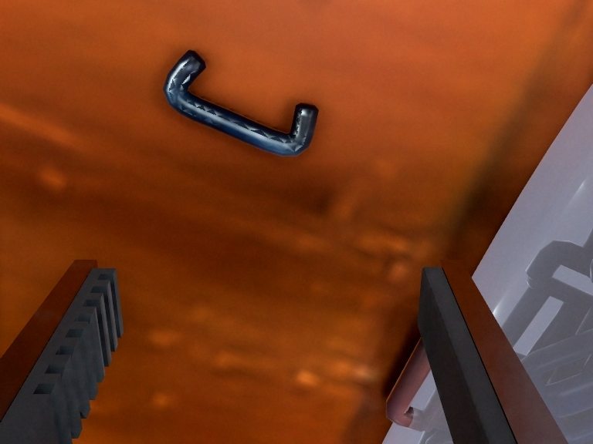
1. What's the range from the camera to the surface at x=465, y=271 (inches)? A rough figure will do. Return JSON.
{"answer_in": 4}
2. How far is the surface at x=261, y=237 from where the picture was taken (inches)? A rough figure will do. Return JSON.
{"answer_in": 6}
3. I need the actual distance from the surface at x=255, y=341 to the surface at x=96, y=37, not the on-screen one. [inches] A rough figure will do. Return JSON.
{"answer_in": 3}
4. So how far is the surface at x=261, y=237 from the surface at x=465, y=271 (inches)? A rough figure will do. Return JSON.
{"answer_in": 2}
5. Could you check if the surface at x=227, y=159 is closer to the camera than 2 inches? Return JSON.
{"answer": false}
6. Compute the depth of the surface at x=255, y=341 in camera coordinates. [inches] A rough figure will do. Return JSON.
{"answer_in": 6}
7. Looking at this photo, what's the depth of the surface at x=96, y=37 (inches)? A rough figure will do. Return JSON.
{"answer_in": 5}
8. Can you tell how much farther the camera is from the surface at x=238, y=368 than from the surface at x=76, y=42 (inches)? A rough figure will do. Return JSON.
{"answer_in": 1}
